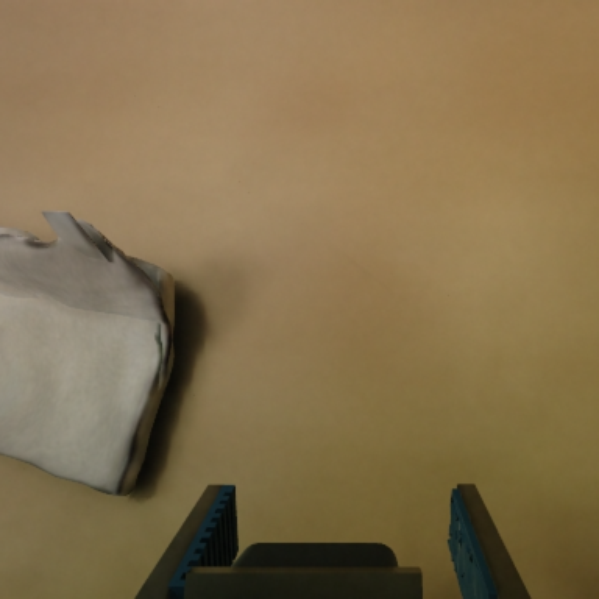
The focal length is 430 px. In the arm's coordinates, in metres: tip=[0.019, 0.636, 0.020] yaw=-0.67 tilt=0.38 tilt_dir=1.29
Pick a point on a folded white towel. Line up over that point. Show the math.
Folded white towel: at (91, 303)
Where the gripper would land: (378, 459)
Offset right in the picture ≈ -0.172 m
Offset up in the picture ≈ 0.091 m
Picture right, in the arm's axes = (cos(yaw), sin(yaw)) = (cos(-0.67), sin(-0.67)) = (0.784, -0.621)
Picture up, in the arm's axes = (-sin(yaw), cos(yaw)) = (0.621, 0.784)
Move = offset right × picture right + offset up × picture up = -0.172 × (0.784, -0.621) + 0.091 × (0.621, 0.784) = (-0.078, 0.178) m
Target = tip + move = (0.019, 0.636) + (-0.078, 0.178) = (-0.059, 0.814) m
Length of the move = √((-0.078)² + 0.178²) = 0.194 m
Lined up before moving (within 0.02 m)? 0.194 ≥ 0.02, so no
